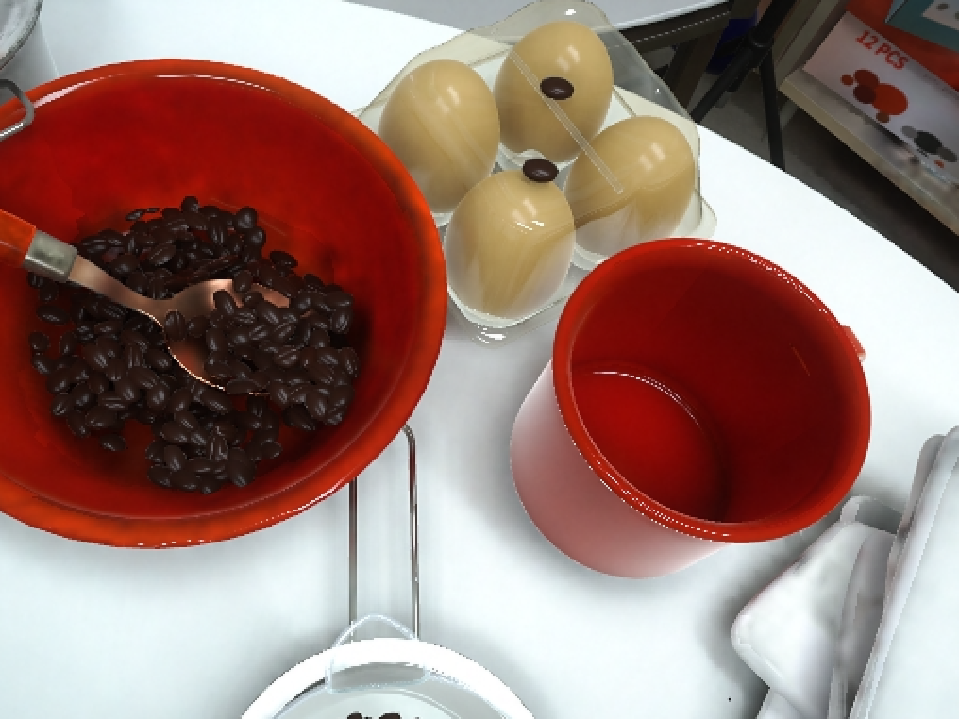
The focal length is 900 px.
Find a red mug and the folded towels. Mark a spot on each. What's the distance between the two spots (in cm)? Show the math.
Red mug: pixel (648, 482), depth: about 31.8 cm
Folded towels: pixel (808, 612), depth: about 28.2 cm
Offset across the image: about 5.5 cm
Depth offset = 31.8 - 28.2 = 3.6 cm
Distance = sqrt(offset across the image^2 + depth offset^2) = sqrt(5.5^2 + 3.6^2) = 6.6 cm
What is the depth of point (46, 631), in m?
0.28
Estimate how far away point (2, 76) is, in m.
0.29
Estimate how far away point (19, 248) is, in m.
0.27
